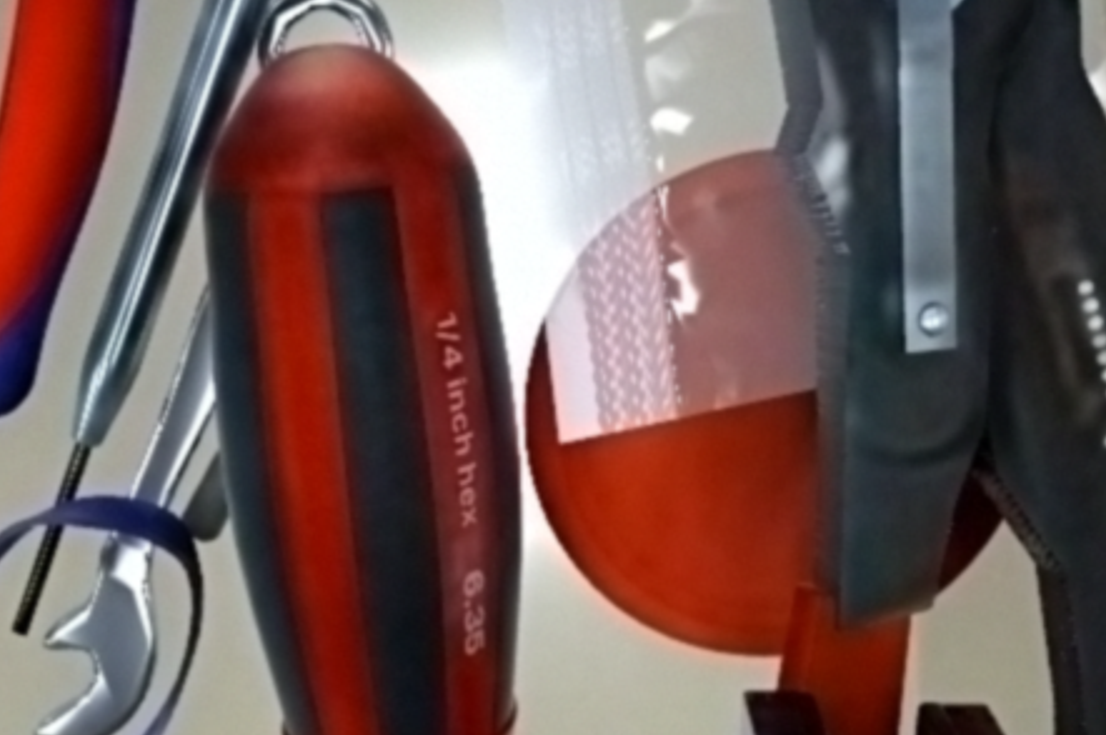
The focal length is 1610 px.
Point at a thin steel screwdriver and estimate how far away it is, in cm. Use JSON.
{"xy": [136, 281], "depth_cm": 17.8}
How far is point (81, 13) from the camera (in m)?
0.16
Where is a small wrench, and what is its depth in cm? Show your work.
Position in the image: (113, 606)
Edge pixels: (46, 635), (157, 647)
Span in the image = sqrt((157 - 46)^2 + (647 - 635)^2) = 112 px
Real span: about 1.3 cm
Depth = focal length * real span / span in the image = 1610 * 1.3 / 112 = 18.7 cm
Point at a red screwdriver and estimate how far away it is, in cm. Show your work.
Position in the image: (371, 308)
Edge pixels: (232, 533), (522, 492)
Span in the image = sqrt((522 - 232)^2 + (533 - 492)^2) = 293 px
Real span: about 3.0 cm
Depth = focal length * real span / span in the image = 1610 * 3.0 / 293 = 16.5 cm
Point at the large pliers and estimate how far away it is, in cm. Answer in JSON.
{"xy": [1039, 253], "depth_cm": 16.2}
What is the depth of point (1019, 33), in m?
0.15
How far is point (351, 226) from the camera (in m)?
0.15
